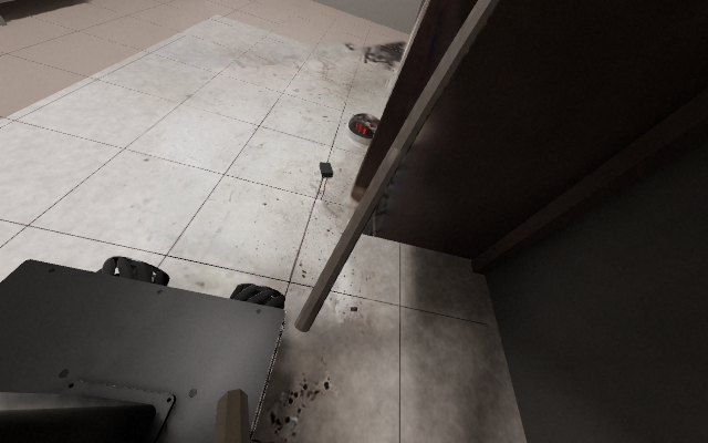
**How far would I have to move to get from the spot at <611, 34> to the spot at <657, 271> in a straight line? Answer in cm.**
54 centimeters

**What distance is the spot at <535, 34> from the camera at? Answer in cm.**
48 centimeters

**Next: the spot at <396, 306> or the spot at <696, 92>, which is closer to the camera?**
the spot at <696, 92>

**Depth reading at the spot at <611, 34>? Answer in cm.**
47 centimeters

**Depth to the spot at <680, 86>, please. Answer in cm.**
52 centimeters

**What's farther from the viewpoint: the spot at <401, 226> or the spot at <657, 271>?**
the spot at <401, 226>

**Measure how far the spot at <535, 34> and the spot at <696, 92> are from each other. Answer in cm.**
41 centimeters

